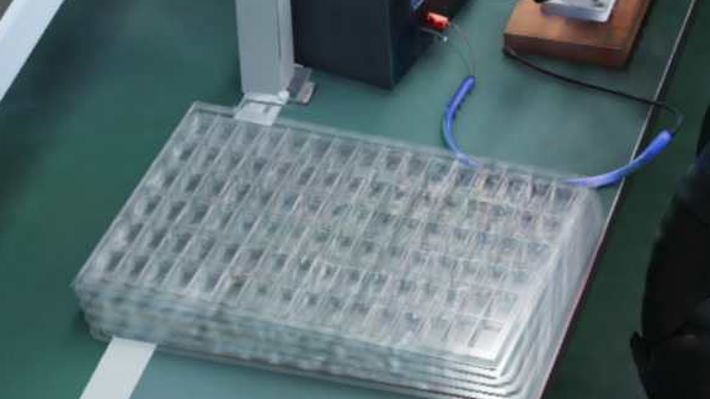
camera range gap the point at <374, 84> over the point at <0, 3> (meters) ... 1.27
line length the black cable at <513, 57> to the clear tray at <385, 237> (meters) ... 0.37
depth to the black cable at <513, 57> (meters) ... 3.69
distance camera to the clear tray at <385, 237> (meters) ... 3.39
